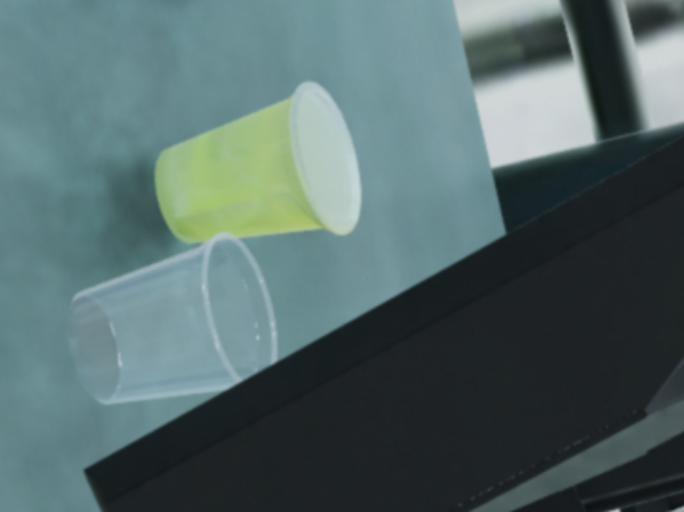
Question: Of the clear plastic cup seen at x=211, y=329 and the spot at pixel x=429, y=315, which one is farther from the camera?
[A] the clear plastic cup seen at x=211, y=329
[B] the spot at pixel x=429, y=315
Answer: A

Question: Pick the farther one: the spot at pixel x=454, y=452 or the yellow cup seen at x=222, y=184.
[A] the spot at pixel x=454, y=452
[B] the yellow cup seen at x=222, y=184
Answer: B

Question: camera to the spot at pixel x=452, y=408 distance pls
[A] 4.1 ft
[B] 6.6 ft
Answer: A

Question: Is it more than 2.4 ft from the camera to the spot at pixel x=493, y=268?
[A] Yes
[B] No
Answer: A

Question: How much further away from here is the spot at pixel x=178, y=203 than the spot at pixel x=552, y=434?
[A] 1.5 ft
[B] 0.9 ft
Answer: A

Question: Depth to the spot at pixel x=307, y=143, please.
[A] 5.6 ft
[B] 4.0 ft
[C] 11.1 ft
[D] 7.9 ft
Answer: A

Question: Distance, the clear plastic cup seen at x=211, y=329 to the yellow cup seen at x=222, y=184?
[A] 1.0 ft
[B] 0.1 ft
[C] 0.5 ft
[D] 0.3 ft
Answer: C

